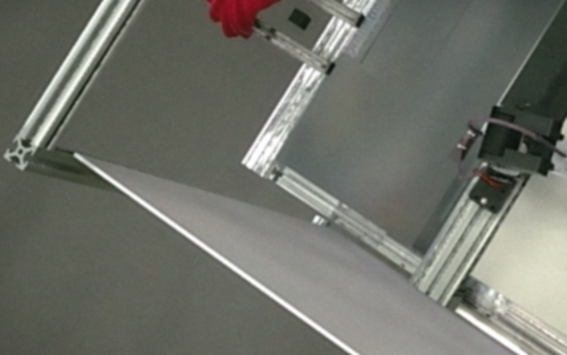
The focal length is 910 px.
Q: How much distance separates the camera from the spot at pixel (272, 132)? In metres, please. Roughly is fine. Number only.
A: 2.0
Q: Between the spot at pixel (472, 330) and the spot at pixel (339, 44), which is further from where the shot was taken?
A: spot at pixel (339, 44)
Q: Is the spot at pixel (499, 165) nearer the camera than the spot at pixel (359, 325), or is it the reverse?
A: spot at pixel (359, 325)
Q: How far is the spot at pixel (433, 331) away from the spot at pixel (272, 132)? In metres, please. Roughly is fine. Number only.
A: 0.7
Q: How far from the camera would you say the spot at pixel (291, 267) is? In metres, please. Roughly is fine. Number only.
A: 1.2
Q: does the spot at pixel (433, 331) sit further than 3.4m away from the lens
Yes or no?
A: no
